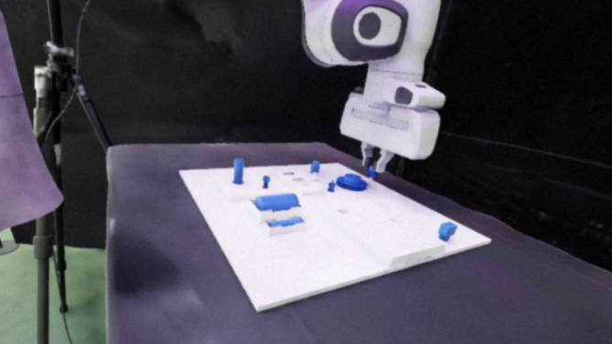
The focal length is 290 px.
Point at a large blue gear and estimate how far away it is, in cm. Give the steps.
Pixel: (353, 179)
Edge pixels: (336, 180), (367, 184)
Span in the image = √((367 - 336)² + (184 - 180)²) = 31 px
Physical span ≈ 6.3 cm
Distance = focal length × physical span / span in the image = 290 × 6.3 / 31 = 58.9 cm
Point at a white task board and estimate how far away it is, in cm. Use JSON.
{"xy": [268, 262], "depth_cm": 32.7}
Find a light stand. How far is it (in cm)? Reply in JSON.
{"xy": [45, 86], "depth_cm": 60.5}
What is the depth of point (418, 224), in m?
0.464
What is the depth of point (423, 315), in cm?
28.9
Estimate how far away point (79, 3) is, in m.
1.064
